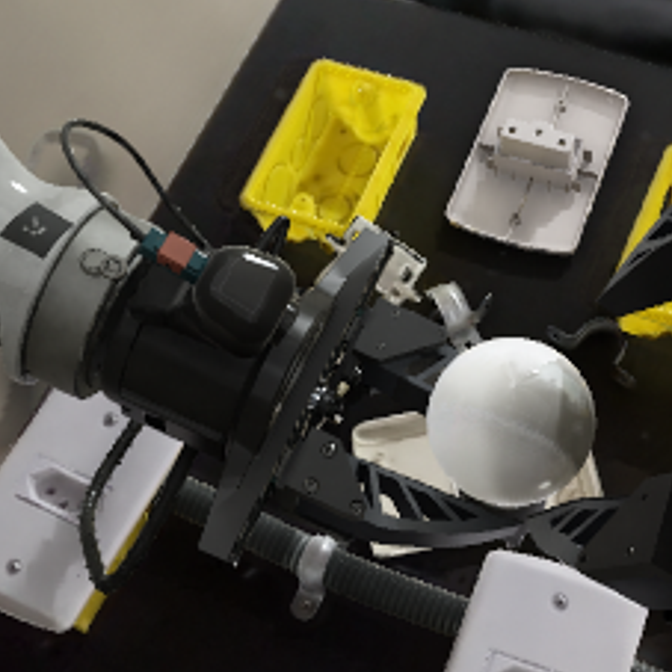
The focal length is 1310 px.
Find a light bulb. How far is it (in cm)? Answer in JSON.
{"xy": [513, 451], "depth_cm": 43.8}
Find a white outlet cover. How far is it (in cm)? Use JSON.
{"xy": [555, 185], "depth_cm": 75.4}
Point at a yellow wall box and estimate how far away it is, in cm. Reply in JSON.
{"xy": [341, 155], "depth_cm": 77.7}
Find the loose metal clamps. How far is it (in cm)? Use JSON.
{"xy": [454, 318], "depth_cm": 70.2}
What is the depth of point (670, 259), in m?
0.421
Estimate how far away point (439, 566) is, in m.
0.649
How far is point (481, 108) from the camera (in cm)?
79.2
